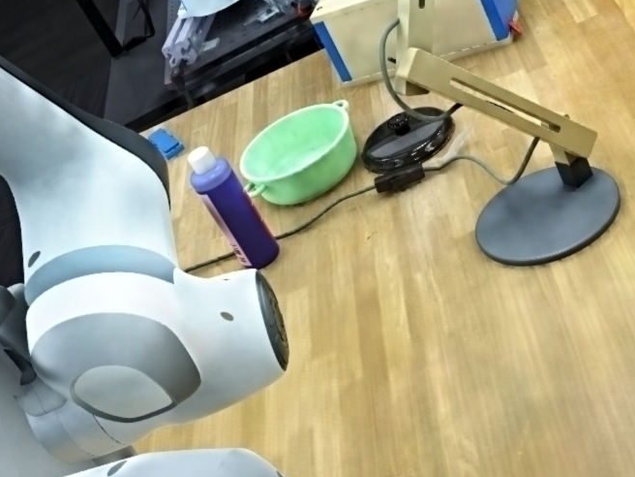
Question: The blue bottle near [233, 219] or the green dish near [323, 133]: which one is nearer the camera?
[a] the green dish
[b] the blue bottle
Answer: [b] the blue bottle

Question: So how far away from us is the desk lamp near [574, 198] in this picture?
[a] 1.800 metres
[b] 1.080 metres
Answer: [b] 1.080 metres

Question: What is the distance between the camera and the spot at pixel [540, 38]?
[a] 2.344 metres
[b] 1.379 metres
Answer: [b] 1.379 metres

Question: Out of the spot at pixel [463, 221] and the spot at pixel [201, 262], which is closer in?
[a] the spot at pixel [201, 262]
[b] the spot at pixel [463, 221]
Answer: [b] the spot at pixel [463, 221]

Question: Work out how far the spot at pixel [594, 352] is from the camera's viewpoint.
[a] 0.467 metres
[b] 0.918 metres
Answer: [b] 0.918 metres

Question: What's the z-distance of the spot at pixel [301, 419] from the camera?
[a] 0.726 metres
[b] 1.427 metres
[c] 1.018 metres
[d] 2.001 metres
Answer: [c] 1.018 metres

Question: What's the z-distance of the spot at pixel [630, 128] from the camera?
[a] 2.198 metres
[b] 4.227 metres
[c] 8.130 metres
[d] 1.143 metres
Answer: [d] 1.143 metres

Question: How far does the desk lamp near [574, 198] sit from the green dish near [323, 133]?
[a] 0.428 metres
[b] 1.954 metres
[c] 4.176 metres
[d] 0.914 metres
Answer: [a] 0.428 metres

